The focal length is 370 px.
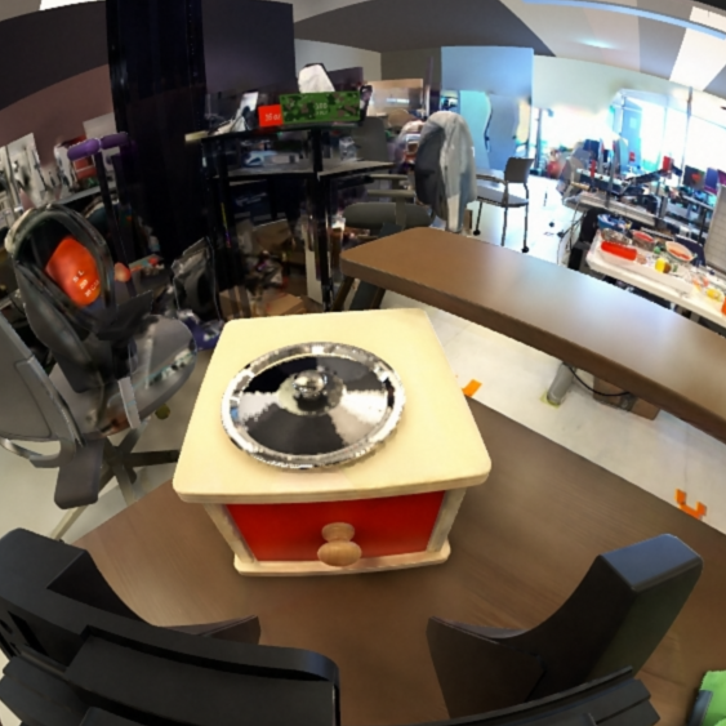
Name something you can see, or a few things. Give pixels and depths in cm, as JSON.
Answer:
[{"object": "silver pot lid", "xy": [304, 393], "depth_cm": 18.7}, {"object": "wooden box", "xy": [455, 455], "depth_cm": 16.3}, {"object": "office chair", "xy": [455, 182], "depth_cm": 145.7}]

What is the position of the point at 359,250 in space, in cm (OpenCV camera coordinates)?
(-0.3, -10.4, 32.9)

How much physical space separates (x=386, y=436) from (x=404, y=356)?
69 mm

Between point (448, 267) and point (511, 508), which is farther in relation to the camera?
point (448, 267)

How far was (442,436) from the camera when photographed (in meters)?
0.172

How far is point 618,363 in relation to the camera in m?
0.188

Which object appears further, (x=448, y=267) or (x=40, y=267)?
(x=40, y=267)

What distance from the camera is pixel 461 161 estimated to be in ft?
4.578

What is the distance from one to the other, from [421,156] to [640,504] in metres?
1.627

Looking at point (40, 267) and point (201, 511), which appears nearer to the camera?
point (201, 511)

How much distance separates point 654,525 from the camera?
0.221m

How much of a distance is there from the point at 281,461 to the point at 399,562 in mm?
122

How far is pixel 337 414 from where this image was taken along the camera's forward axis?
17.9cm

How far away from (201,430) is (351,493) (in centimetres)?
8.4

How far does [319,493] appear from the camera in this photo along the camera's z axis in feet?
0.490

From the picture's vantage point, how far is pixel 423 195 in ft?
5.181

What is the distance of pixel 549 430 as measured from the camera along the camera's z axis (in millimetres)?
1237

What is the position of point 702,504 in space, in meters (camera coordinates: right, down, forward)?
(1.267, 0.521, 0.873)
